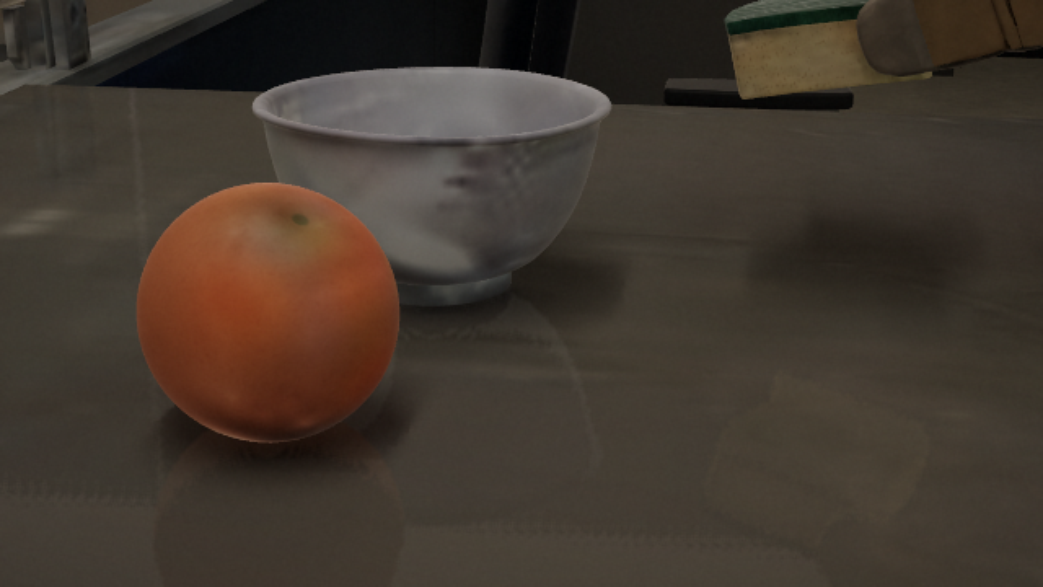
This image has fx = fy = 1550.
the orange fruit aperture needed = 0.072 meters
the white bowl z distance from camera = 0.518 meters
